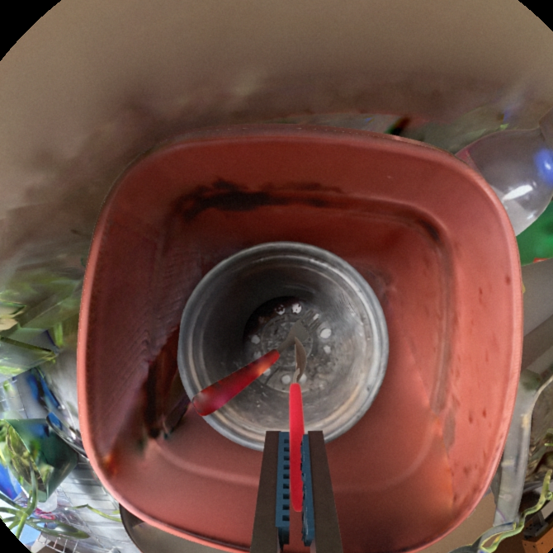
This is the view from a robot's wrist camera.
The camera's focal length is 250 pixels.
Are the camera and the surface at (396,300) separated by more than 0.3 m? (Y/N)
N

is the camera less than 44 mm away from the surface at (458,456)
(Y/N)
N

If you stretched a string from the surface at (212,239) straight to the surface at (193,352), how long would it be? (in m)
0.090 m or so.

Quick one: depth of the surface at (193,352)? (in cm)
It's roughly 18.3 cm from the lens.

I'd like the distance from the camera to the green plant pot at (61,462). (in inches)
It's roughly 8.4 in from the lens.

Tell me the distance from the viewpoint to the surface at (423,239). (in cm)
It's about 15.2 cm away.

